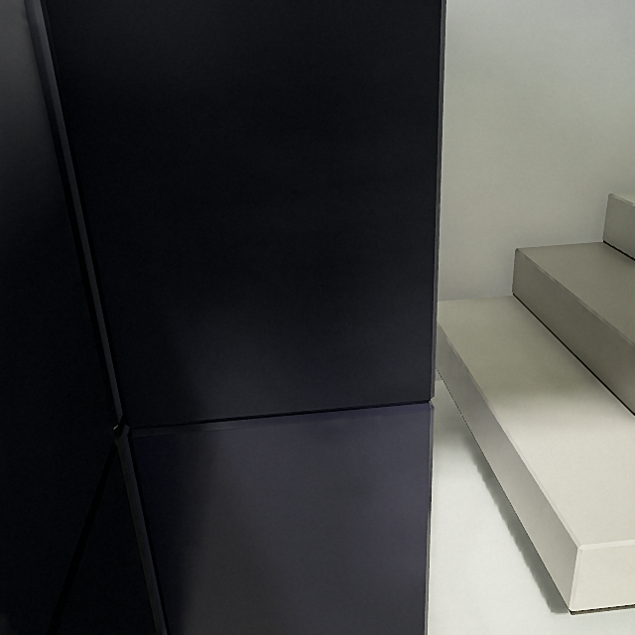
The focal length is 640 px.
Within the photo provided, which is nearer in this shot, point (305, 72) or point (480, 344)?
point (305, 72)

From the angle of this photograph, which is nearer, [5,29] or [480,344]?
[5,29]

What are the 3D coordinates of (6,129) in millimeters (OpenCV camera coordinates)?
(-49, -29, 100)

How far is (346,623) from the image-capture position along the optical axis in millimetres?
186

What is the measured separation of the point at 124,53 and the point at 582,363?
22.0 cm

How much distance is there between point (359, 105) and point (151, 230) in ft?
0.164

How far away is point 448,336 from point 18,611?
9.23 inches

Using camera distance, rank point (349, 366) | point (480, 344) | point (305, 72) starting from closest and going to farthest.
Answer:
point (305, 72) → point (349, 366) → point (480, 344)

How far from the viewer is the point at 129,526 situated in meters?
0.156

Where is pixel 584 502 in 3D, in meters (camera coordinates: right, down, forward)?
(0.080, 0.055, 0.192)

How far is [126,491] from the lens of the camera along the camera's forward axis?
156 millimetres

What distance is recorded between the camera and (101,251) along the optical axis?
5.33 inches

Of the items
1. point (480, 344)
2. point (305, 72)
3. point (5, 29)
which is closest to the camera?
point (5, 29)

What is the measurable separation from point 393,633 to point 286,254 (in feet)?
0.398

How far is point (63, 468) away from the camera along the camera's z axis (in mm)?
114

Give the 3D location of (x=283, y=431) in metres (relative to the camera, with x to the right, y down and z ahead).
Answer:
(-0.008, 0.028, 0.157)

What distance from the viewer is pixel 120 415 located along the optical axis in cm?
15.6

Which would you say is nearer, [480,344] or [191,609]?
[191,609]

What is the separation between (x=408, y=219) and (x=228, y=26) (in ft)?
0.173

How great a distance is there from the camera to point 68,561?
113 millimetres

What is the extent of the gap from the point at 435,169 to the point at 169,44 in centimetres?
5.8

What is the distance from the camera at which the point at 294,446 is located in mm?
160

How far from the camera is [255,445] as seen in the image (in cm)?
15.8
